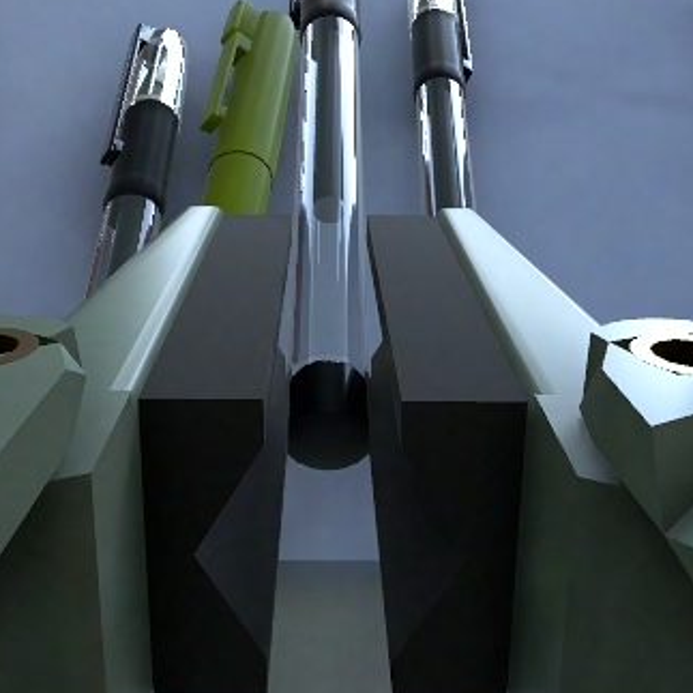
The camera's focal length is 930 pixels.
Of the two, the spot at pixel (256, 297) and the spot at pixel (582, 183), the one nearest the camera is the spot at pixel (256, 297).
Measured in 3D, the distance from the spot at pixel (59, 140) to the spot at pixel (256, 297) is 0.13m.
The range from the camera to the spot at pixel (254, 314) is 0.07m.
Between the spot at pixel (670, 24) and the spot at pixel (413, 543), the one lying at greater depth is the spot at pixel (670, 24).
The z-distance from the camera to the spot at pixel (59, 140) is 0.19m.
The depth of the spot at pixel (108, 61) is 0.21m.
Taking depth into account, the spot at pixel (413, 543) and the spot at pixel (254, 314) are 0.02m apart.
